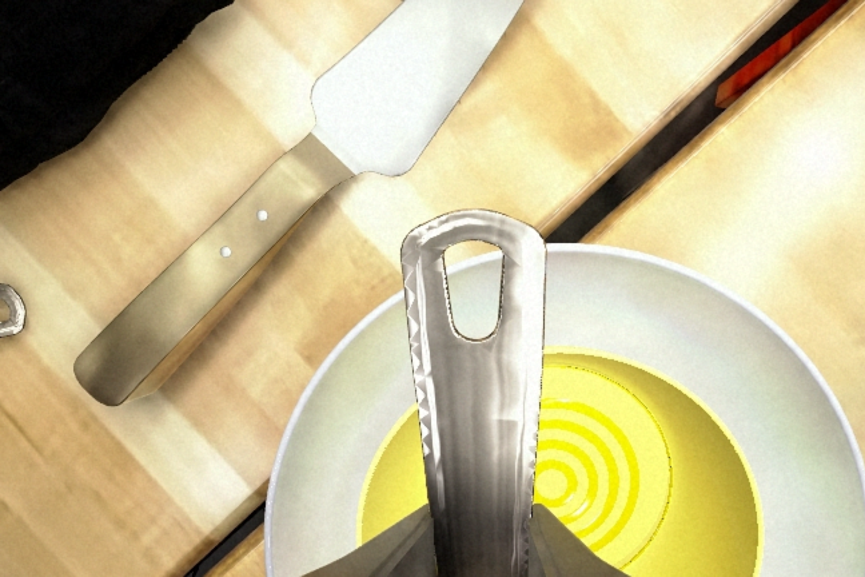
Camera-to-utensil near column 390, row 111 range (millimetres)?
approximately 263mm

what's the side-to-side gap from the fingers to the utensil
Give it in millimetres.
left 43mm

